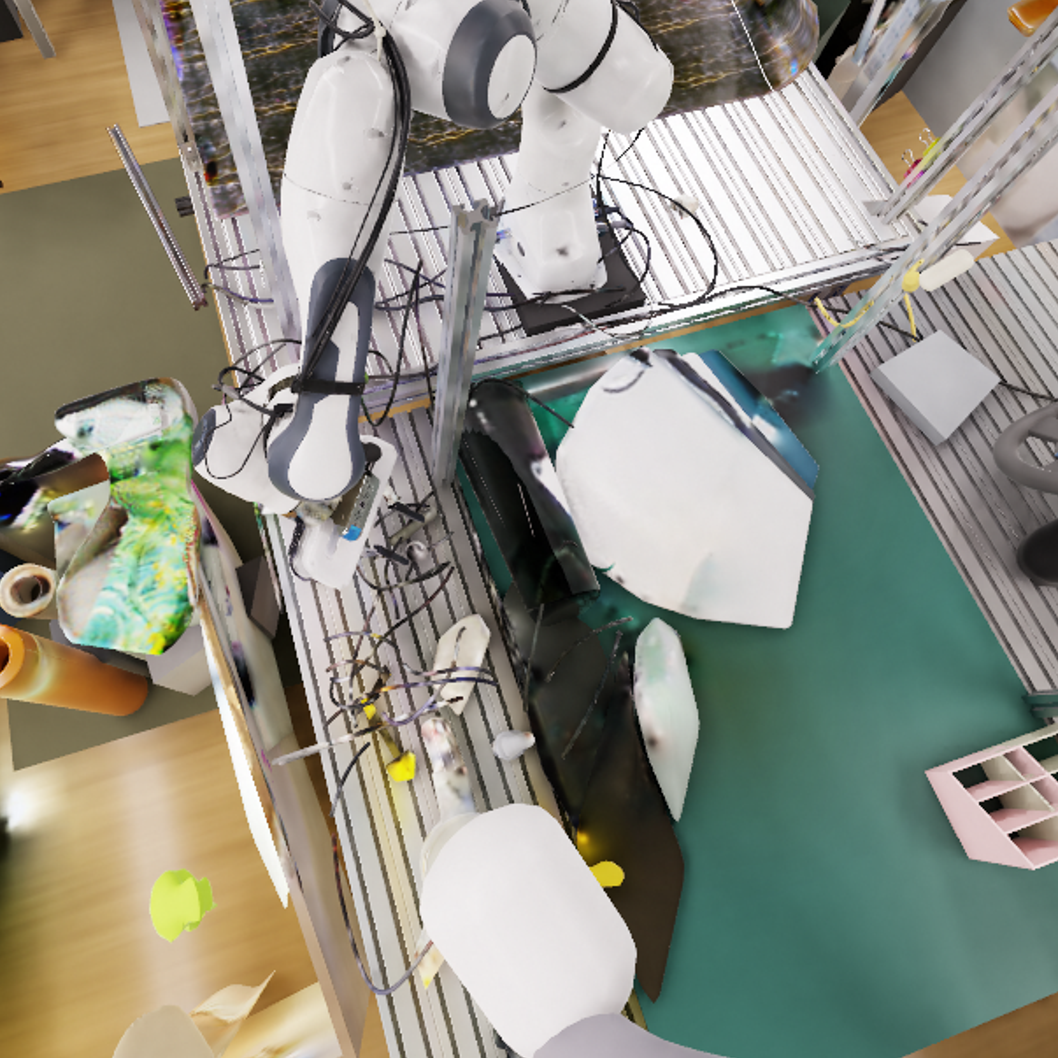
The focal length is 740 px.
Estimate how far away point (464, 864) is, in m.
0.588
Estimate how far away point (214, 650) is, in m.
1.186
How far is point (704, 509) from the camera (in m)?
1.097
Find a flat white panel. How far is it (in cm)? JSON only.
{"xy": [688, 476], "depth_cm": 111.6}
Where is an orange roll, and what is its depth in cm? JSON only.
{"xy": [7, 671], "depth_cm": 111.7}
